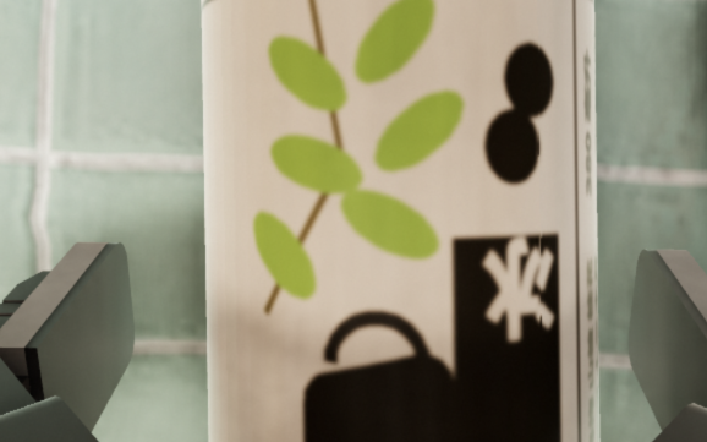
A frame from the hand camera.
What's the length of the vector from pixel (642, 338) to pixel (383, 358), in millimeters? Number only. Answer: 51
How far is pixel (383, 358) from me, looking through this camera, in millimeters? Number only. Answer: 112
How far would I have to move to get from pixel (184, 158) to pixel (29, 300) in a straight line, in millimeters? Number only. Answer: 59
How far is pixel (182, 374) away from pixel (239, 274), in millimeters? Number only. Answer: 63
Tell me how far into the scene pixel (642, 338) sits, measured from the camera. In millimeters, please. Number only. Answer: 140
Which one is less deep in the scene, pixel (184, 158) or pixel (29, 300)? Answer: pixel (29, 300)
